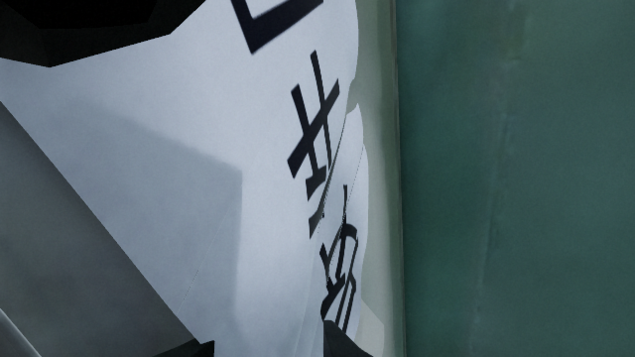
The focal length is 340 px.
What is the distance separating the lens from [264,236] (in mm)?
108

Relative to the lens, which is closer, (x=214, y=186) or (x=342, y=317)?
(x=214, y=186)

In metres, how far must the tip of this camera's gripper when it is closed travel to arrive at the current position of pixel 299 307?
0.017

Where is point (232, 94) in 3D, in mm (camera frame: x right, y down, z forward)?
(-24, -24, 96)

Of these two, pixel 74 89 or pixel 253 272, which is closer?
pixel 74 89

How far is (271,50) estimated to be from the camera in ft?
0.376

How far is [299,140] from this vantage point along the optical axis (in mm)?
133

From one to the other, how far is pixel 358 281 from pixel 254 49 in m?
0.204

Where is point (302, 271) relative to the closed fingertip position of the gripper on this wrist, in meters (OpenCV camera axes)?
(0.006, -0.017, 0.019)

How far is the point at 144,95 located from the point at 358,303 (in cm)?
22.2

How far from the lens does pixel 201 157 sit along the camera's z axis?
84 millimetres

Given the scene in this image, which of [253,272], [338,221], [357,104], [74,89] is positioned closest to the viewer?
[74,89]

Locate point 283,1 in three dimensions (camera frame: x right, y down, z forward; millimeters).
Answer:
(-13, -65, 123)

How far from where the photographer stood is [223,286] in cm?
9.0

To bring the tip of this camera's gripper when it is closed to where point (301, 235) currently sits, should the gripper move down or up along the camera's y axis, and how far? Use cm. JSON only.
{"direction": "up", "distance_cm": 3.1}

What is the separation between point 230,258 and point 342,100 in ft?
0.426

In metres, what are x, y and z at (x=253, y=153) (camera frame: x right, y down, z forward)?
(-0.020, -0.008, 0.104)

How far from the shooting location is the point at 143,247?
0.224 feet

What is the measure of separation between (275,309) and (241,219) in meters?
0.035

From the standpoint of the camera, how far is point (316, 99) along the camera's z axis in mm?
149

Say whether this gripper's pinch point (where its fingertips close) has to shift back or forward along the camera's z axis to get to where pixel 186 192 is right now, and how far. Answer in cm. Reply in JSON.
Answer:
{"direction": "back", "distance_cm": 3.4}

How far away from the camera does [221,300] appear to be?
89 millimetres

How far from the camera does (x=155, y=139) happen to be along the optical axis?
0.072 meters

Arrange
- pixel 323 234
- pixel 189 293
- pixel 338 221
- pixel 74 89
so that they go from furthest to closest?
pixel 338 221
pixel 323 234
pixel 189 293
pixel 74 89

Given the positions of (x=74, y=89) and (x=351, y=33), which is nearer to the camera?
(x=74, y=89)

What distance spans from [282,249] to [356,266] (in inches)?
5.98
